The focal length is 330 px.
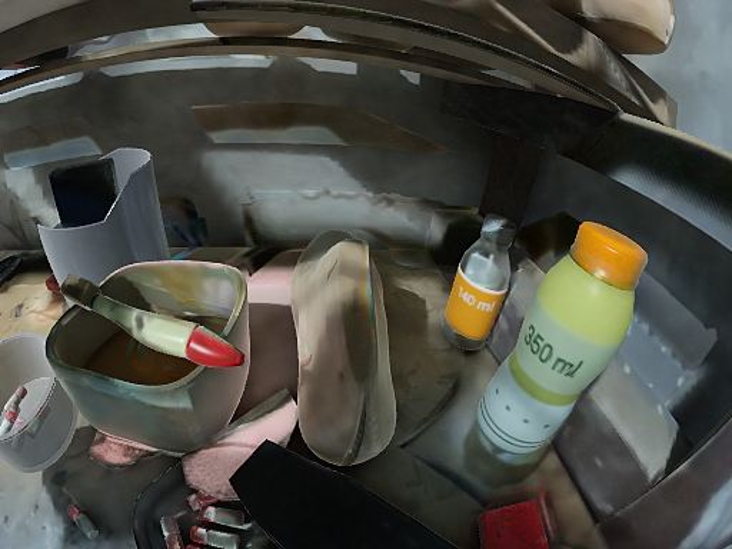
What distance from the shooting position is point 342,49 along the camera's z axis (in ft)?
0.690

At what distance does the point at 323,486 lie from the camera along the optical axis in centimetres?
14.0

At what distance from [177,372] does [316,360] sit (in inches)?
3.65

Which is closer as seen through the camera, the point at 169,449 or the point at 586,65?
the point at 586,65

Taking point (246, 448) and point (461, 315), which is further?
point (461, 315)

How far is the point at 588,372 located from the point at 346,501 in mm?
137

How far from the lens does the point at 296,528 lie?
0.117m

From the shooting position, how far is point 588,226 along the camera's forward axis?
13.6 cm

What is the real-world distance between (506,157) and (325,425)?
0.347 metres

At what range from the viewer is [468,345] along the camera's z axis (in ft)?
0.896

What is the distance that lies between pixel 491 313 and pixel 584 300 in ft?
0.410

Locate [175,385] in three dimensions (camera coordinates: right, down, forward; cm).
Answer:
(-8.5, 4.9, 12.5)

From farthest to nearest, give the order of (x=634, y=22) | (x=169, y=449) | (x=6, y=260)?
1. (x=6, y=260)
2. (x=169, y=449)
3. (x=634, y=22)

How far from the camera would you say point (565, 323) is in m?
0.138

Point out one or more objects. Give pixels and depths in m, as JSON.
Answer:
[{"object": "small cylinder", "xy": [230, 518], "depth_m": 0.118}, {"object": "yellow-green bottle", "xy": [556, 350], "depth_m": 0.143}, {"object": "glue brush", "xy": [143, 322], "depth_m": 0.139}]

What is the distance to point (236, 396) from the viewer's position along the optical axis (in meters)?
0.184

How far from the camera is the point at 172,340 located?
135mm

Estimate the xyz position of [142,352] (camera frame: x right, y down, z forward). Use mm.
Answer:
(-154, 54, 189)
